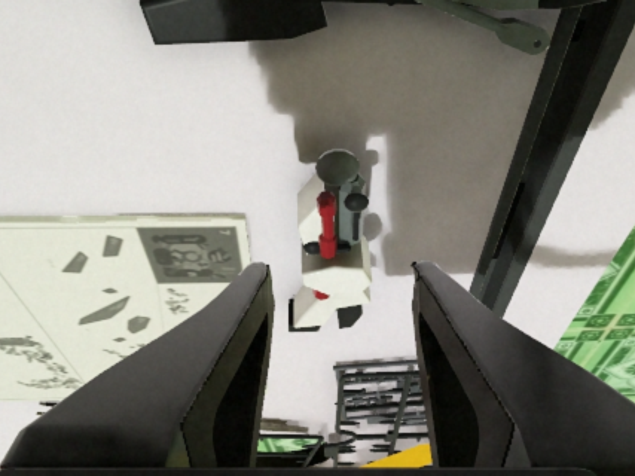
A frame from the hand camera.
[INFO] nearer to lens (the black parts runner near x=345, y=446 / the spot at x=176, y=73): the spot at x=176, y=73
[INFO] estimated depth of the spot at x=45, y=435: 6.5 cm
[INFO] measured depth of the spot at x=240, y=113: 14.8 cm
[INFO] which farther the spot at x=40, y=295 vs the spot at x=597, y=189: the spot at x=40, y=295
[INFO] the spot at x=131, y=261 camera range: 19.5 cm
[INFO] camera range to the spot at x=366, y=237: 19.2 cm
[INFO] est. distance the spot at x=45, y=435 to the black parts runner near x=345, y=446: 30.9 cm
